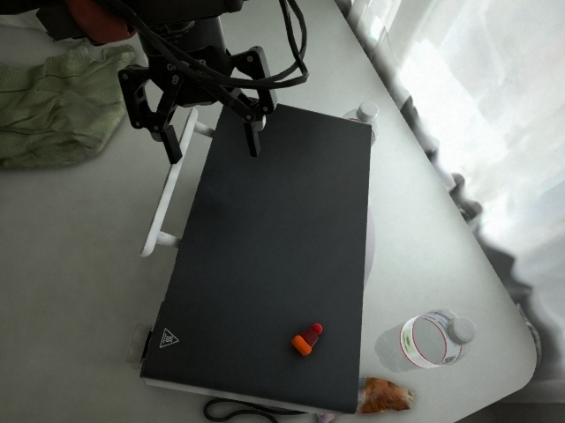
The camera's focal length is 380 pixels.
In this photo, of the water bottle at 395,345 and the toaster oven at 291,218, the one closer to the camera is the toaster oven.
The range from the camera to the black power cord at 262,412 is 50.6 cm.
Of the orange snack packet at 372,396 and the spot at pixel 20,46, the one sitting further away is the spot at pixel 20,46.
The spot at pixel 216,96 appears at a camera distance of 36.3 cm.
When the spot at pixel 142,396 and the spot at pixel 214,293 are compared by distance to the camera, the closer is the spot at pixel 214,293.
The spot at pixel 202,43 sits 33.0 cm from the camera.
